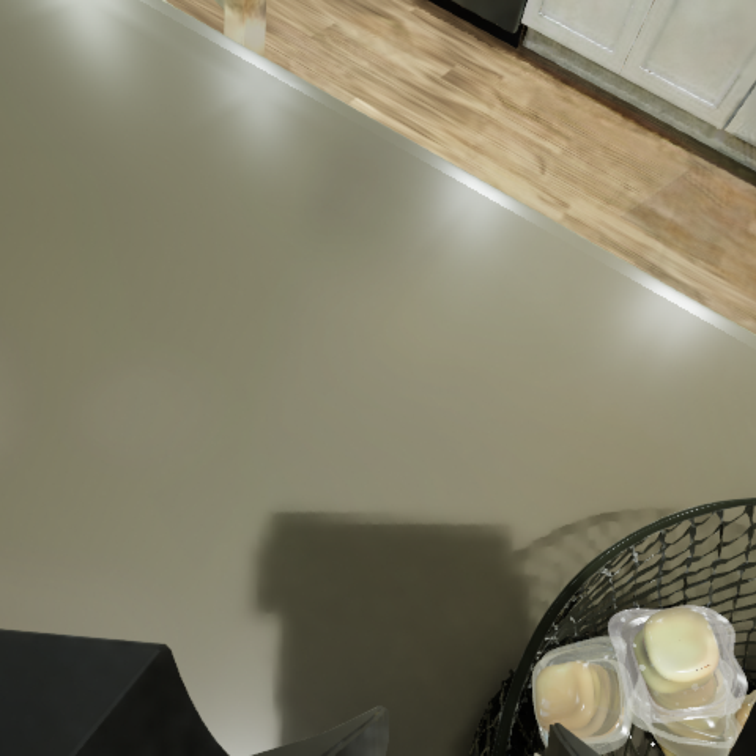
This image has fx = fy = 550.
Robot, how far forward along the gripper's pointing direction is pixel <178, 640> from your fingertips?

~53 millimeters

left or right of the gripper, pixel <359, 370>?

left

How far must the jaws travel forward to reach the level of pixel <359, 370>?

~164 millimeters

For pixel <178, 640>, what's the left/right correction for the gripper?

left 114 millimeters

